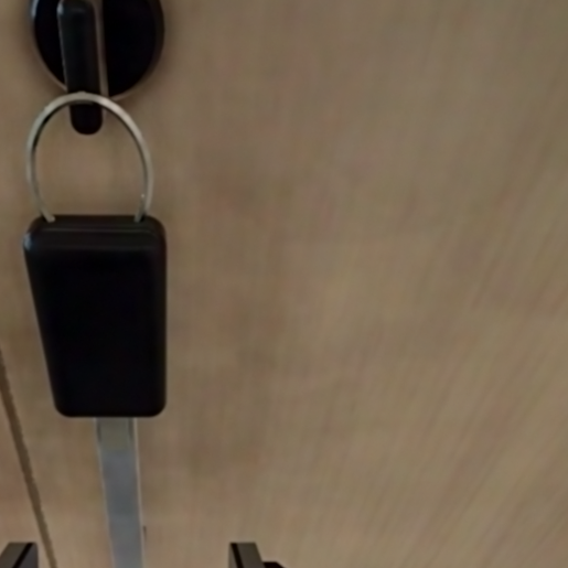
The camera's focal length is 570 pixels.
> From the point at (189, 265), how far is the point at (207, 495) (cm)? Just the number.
9
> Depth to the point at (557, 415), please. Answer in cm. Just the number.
18
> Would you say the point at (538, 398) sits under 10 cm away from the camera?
no
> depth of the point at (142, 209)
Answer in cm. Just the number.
9
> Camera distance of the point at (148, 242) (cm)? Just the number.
9
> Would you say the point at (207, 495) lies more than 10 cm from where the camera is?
yes
